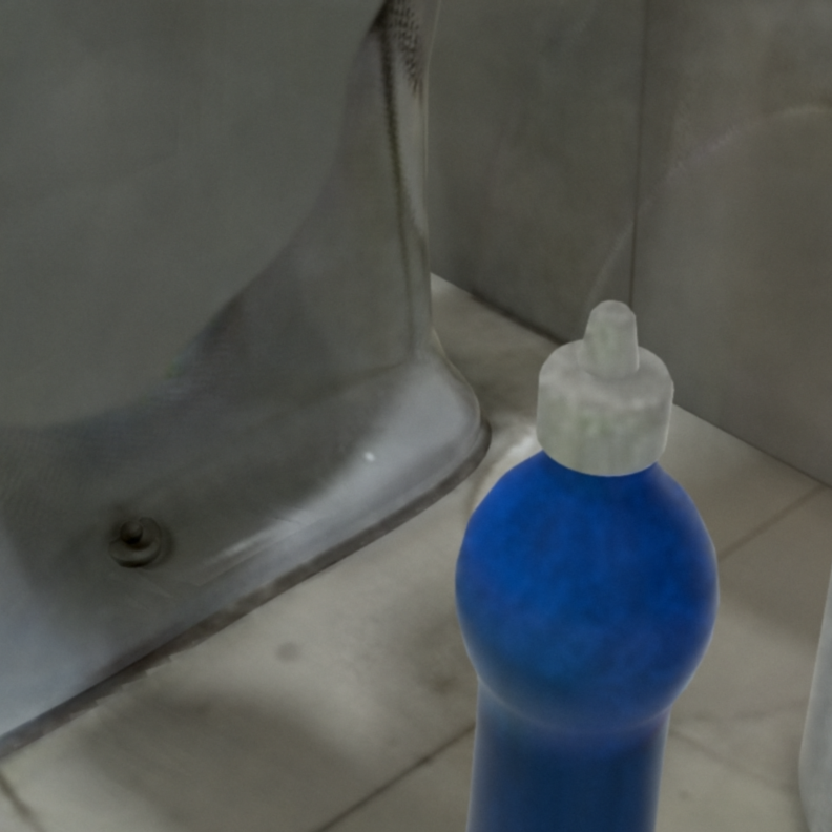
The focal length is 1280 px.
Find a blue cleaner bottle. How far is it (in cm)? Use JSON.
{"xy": [560, 549], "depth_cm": 29.6}
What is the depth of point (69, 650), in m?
0.555
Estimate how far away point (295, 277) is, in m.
0.626
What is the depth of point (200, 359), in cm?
60.7
